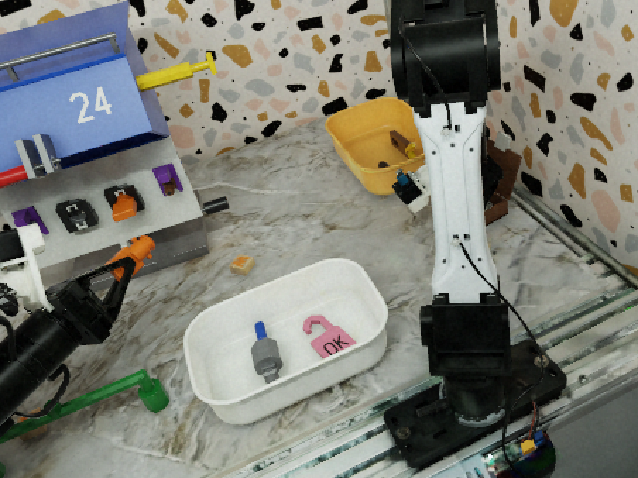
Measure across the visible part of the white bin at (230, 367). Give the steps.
Real size ≈ 24.9 cm
Opposite edges: (190, 383), (382, 296)
Size in the image = √((382 - 190)² + (383 - 296)²) = 211 px
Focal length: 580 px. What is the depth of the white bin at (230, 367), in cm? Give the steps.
Depth = focal length × real size / size in the image = 580 × 24.9 / 211 = 68.4 cm
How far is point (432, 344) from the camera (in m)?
0.588
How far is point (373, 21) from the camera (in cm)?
123.3
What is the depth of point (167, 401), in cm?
72.7
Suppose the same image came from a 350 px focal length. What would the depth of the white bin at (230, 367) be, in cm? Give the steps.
Depth = focal length × real size / size in the image = 350 × 24.9 / 211 = 41.3 cm
